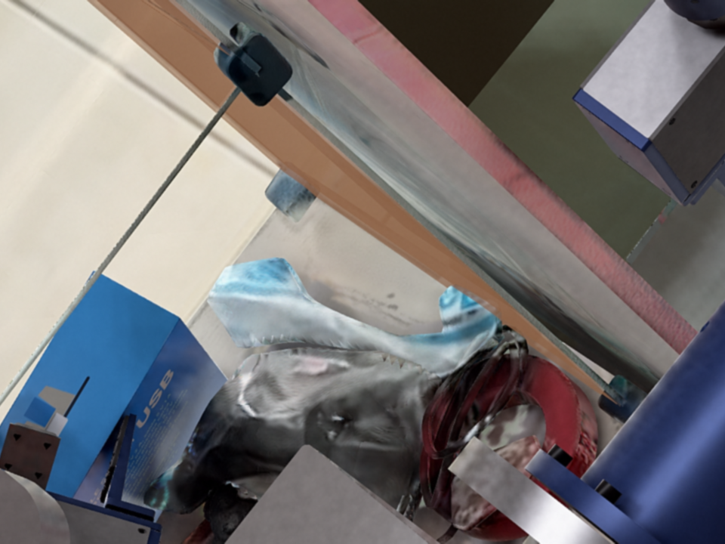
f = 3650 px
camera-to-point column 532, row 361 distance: 2.03 m
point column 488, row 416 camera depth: 2.01 m
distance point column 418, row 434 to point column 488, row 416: 0.05 m
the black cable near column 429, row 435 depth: 2.02 m
